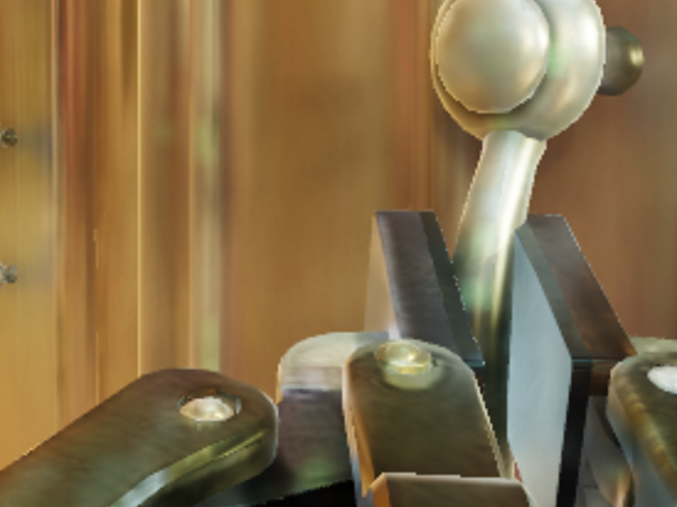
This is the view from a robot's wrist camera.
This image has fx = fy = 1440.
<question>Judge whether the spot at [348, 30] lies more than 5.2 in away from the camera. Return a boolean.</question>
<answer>True</answer>
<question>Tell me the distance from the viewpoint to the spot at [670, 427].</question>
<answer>0.122 m</answer>
